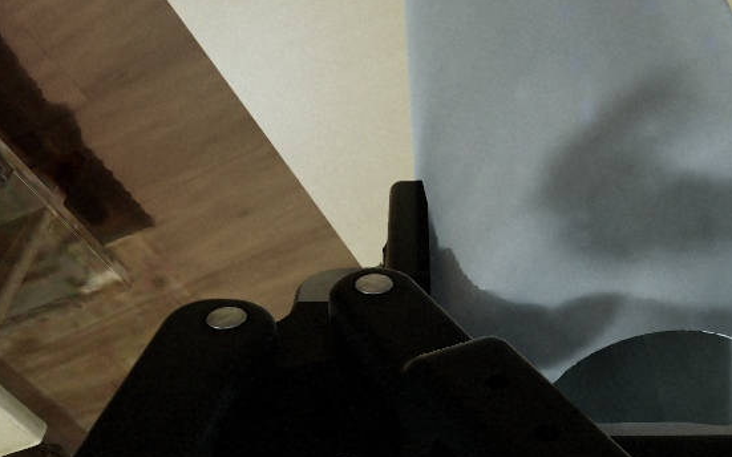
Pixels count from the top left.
Please tell me the depth of the surface at <509, 421> as seen from the camera. In meters, please. Return JSON.
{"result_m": 0.09}

Please tell me the depth of the surface at <20, 290> as seen from the camera. In meters, please. Return JSON.
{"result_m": 1.46}

Please tell me the depth of the surface at <146, 452> as seen from the camera. In meters, please. Return JSON.
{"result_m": 0.09}

Please tell me the depth of the surface at <43, 150> as seen from the camera. In meters, please. Return JSON.
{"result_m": 1.45}

Please tell me the depth of the surface at <137, 12> as seen from the camera. In meters, please. Return JSON.
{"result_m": 1.27}

